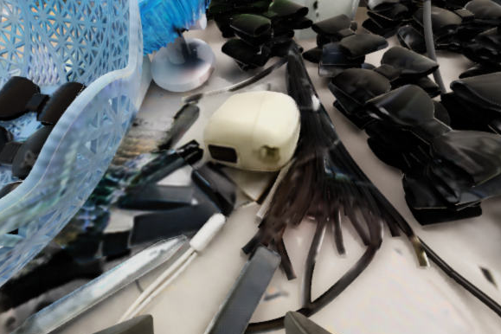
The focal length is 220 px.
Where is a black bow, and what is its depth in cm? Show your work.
Position in the image: (393, 65)
Edges: (342, 92), (423, 55)
Span in pixels = sqrt((423 - 342)^2 + (92 - 55)^2) = 89 px
Physical span: about 6.3 cm
Depth = focal length * physical span / span in pixels = 220 * 6.3 / 89 = 15.6 cm
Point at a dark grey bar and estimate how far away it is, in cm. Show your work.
Position in the image: (230, 311)
Edges: (227, 295), (255, 310)
Span in pixels = sqrt((255 - 227)^2 + (310 - 295)^2) = 32 px
Physical span: about 1.4 cm
Depth = focal length * physical span / span in pixels = 220 * 1.4 / 32 = 9.6 cm
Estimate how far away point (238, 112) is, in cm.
13.8
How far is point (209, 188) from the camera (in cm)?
13.9
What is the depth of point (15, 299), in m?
0.118
